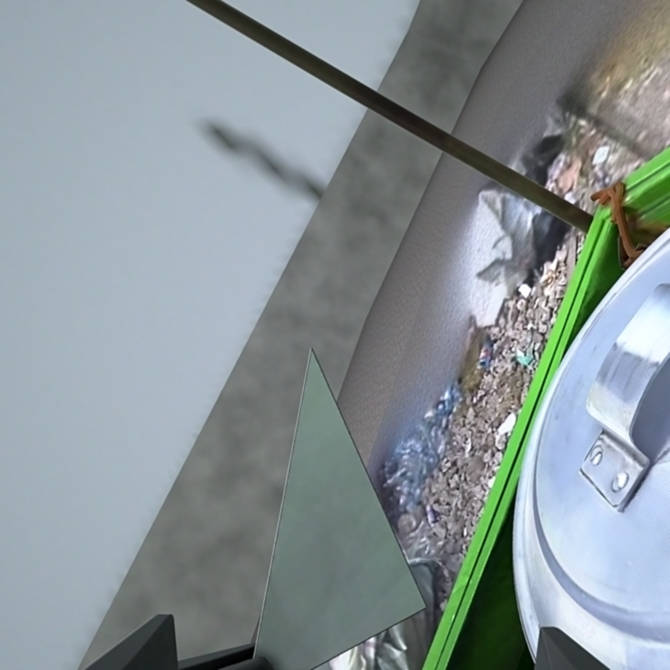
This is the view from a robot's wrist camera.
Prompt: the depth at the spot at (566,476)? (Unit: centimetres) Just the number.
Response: 26.2

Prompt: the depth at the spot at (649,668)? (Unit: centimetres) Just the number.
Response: 18.1

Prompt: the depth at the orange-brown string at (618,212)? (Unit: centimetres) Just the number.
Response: 41.7

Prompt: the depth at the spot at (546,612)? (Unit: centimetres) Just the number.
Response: 24.8

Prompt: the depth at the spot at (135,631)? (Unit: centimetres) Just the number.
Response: 9.1

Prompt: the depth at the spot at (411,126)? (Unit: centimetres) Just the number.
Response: 46.7

